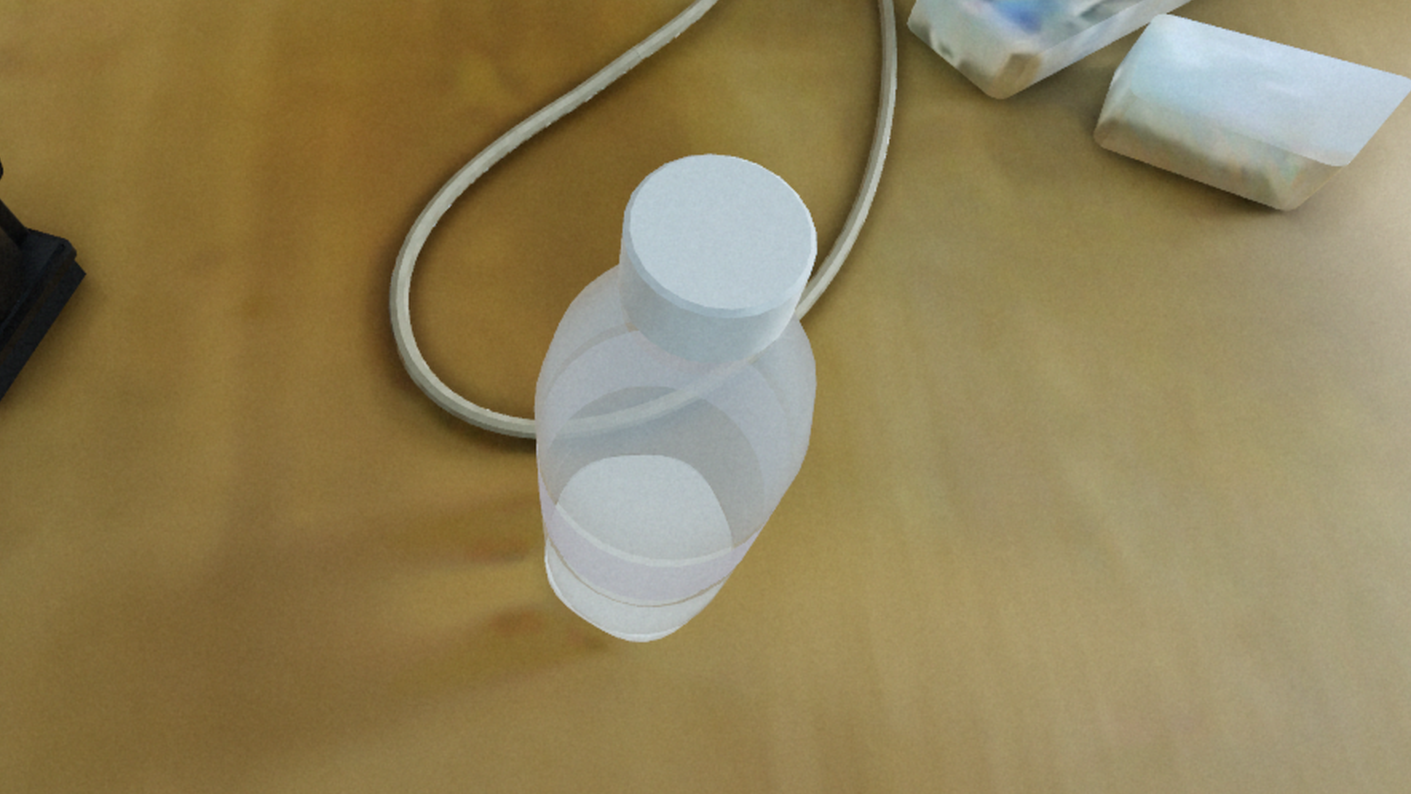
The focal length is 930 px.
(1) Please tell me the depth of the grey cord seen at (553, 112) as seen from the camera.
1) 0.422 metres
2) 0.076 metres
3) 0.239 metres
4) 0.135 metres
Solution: 1
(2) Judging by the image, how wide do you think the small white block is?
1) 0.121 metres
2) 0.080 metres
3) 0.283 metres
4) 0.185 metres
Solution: 2
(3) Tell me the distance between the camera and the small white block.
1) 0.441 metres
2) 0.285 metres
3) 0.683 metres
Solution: 1
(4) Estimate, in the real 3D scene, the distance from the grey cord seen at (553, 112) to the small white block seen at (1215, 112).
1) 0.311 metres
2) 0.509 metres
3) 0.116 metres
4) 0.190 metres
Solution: 1
